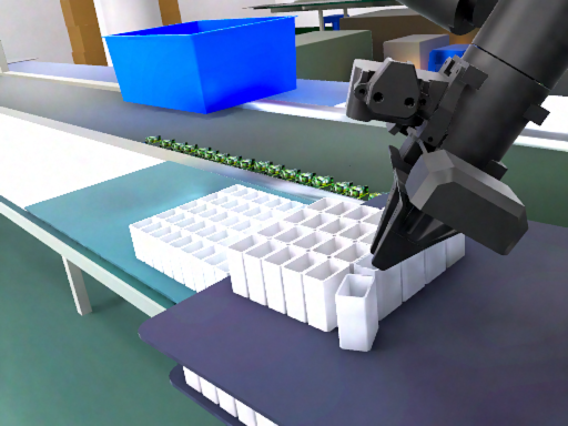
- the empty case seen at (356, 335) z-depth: 450 mm
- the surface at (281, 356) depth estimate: 460 mm
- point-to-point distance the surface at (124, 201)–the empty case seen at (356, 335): 667 mm
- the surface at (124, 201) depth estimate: 1016 mm
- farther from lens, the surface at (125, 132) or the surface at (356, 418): the surface at (125, 132)
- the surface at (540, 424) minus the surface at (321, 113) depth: -1145 mm
